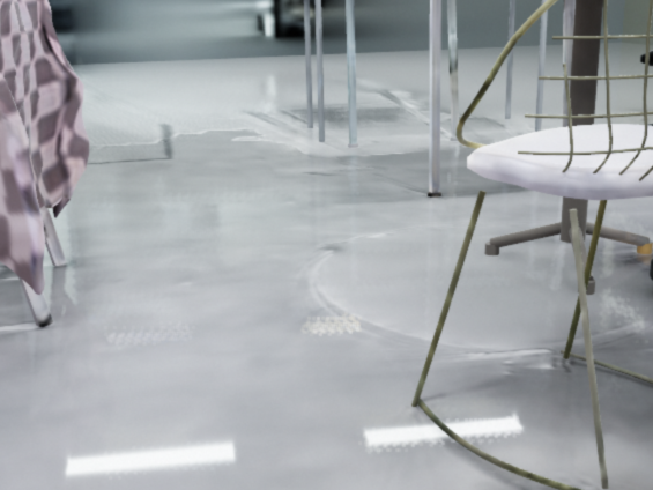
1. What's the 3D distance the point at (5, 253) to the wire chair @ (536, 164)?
1.17 m
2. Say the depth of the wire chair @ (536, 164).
1.25 m
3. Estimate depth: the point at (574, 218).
1.20 m
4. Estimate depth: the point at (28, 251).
1.90 m
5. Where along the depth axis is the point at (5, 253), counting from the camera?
1.90 m
